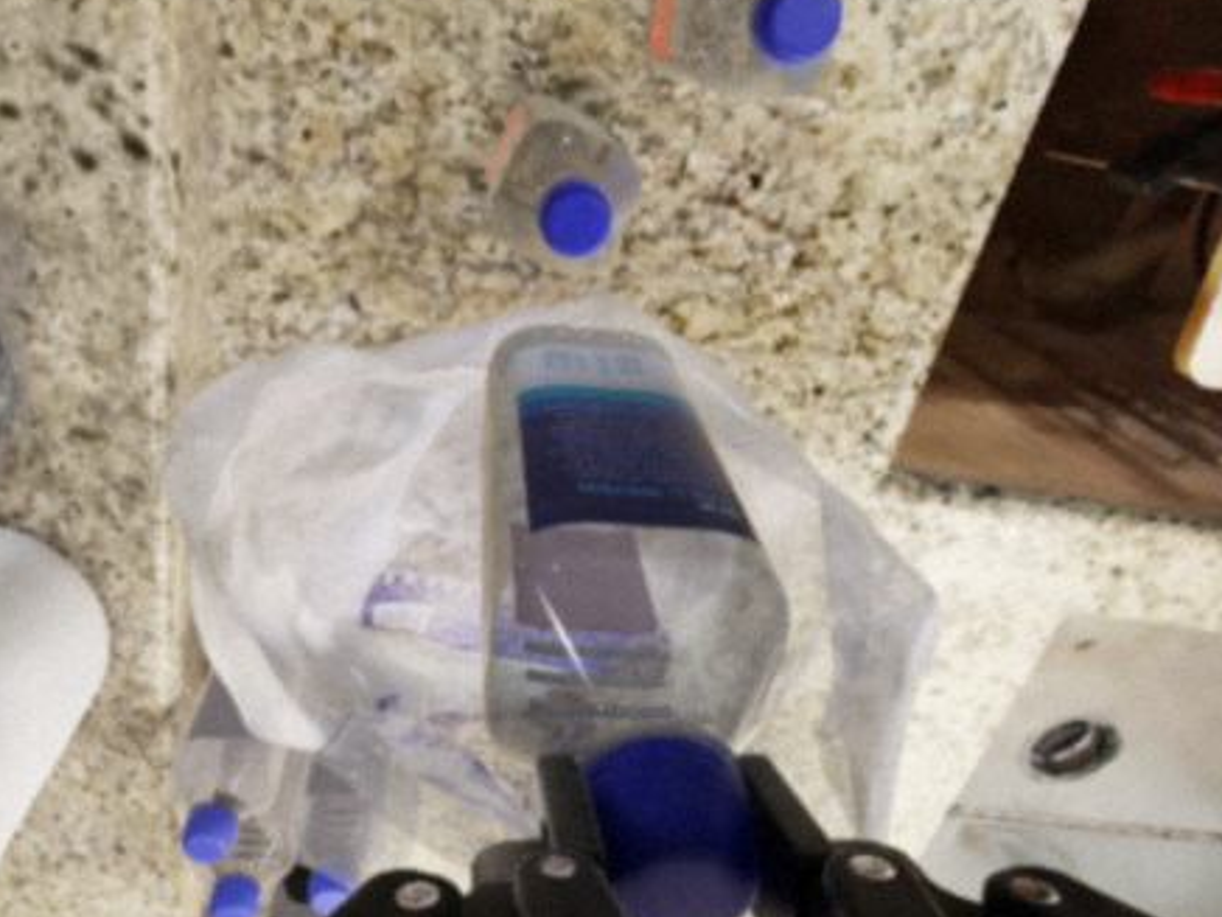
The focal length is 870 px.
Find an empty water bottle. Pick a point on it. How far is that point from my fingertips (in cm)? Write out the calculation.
Where the fingertips would meet: at (649, 808), depth ≈ 16.2 cm
Empty water bottle: at (646, 593), depth ≈ 16.4 cm
Forward = object depth − fingertip depth = 16.4 − 16.2 = 0.2 cm
Right of the fingertips ≈ 0.0 cm
Down from the fingertips ≈ -4.0 cm
Straight-line distance = √(forward² + right² + down²) = √(0.2² + 0.0² + (-4.0)²) = 4.0 cm
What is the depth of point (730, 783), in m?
0.145
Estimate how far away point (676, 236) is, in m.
0.541
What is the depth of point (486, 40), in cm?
48.5
